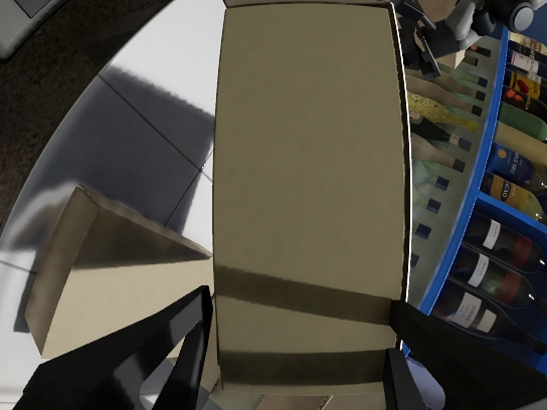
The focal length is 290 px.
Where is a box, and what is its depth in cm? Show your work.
Position in the image: (328, 269)
Opposite edges: (212, 194), (412, 194)
Size in pixels = 412 − 212 = 200 px
True size ≈ 7.0 cm
Depth = focal length × true size ÷ size in pixels = 290 × 7.0 ÷ 200 = 10.2 cm
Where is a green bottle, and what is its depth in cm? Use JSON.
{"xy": [510, 112], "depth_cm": 58.6}
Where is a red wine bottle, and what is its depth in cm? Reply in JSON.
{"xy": [478, 306], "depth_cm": 49.2}
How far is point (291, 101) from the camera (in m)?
0.09
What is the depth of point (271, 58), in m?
0.09
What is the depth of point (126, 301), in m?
0.26
